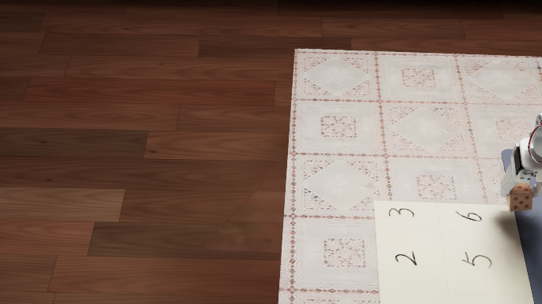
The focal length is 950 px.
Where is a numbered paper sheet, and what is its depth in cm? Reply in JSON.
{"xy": [454, 287], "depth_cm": 119.3}
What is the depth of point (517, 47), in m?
3.050
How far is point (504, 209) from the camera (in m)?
1.305
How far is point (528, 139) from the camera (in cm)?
119.3
